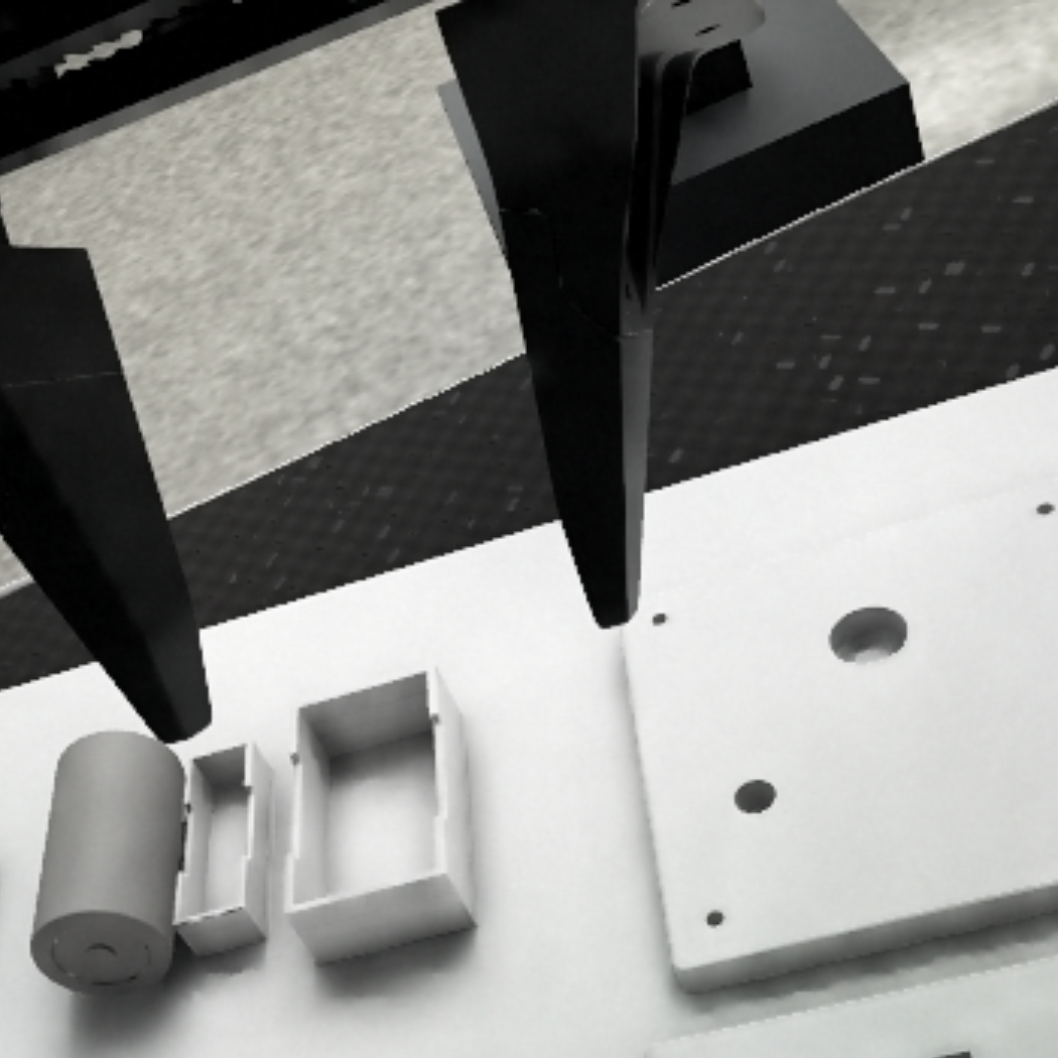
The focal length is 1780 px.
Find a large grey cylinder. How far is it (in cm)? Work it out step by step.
Position in the image: (98, 856)
Edges: (94, 993), (132, 732)
Size in the image = √((132 - 94)² + (993 - 732)²) = 264 px
Actual size ≈ 6.5 cm
Distance from the camera = focal length · actual size / size in the image = 1780 · 6.5 / 264 = 43.8 cm
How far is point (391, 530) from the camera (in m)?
0.520
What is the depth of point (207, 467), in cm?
204.0
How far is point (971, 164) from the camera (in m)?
0.528
